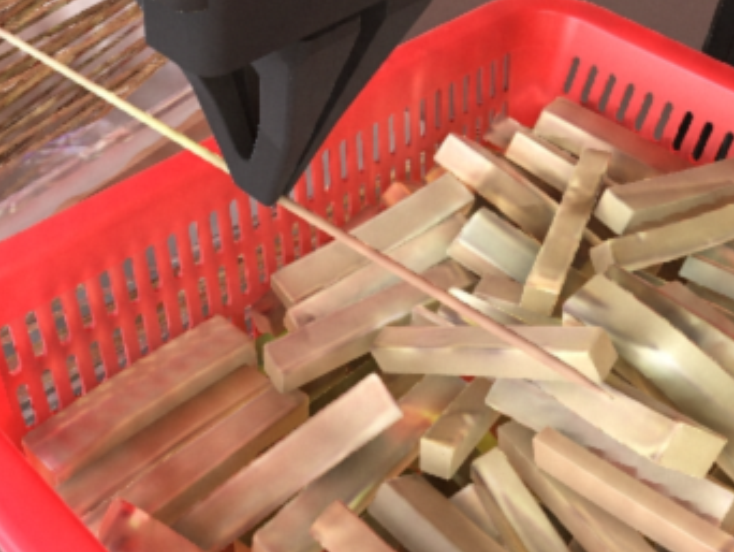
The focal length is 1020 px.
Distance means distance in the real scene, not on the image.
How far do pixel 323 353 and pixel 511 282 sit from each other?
3.06 inches

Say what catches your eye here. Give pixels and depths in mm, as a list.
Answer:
- rectangular strip (659, 237): 386 mm
- wooden skewer (488, 325): 241 mm

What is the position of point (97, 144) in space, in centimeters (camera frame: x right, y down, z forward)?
(-11.8, -5.7, 43.6)

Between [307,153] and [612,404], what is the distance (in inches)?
4.71

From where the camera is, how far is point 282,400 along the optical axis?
14.61 inches

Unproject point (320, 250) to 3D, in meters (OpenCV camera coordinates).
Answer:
(-0.019, -0.010, 0.407)

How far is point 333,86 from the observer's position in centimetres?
24.3

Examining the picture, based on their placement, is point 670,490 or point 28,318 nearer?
point 670,490

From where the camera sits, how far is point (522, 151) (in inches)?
17.86

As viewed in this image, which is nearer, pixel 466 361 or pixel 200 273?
pixel 466 361

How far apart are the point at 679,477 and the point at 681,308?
2.25 inches

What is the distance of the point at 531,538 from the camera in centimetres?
32.9

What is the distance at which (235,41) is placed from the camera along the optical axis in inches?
7.43

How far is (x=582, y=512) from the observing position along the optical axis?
1.045 ft

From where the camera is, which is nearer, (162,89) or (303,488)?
(303,488)

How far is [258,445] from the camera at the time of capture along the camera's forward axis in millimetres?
362

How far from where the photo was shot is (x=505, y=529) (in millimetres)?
337

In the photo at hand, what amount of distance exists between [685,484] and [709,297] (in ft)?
0.336
